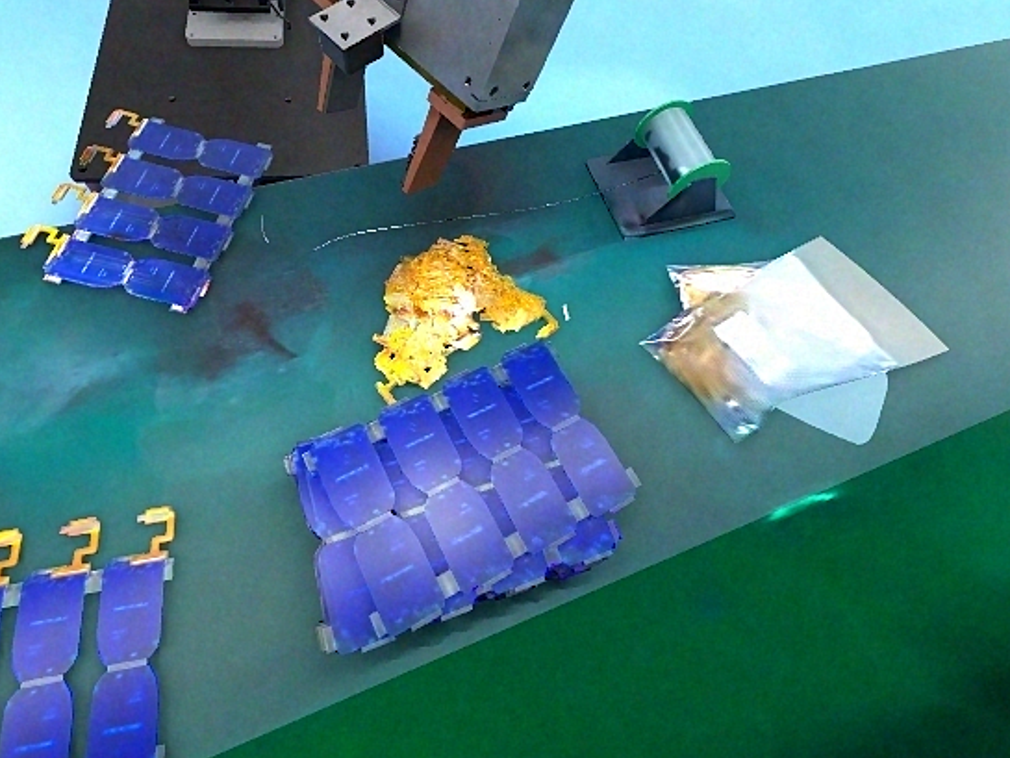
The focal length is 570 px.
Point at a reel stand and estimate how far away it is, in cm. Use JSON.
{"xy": [681, 149], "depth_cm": 46.4}
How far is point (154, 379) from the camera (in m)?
0.393
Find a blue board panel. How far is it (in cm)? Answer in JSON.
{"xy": [527, 503], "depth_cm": 32.9}
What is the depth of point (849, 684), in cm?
35.7
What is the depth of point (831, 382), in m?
0.448
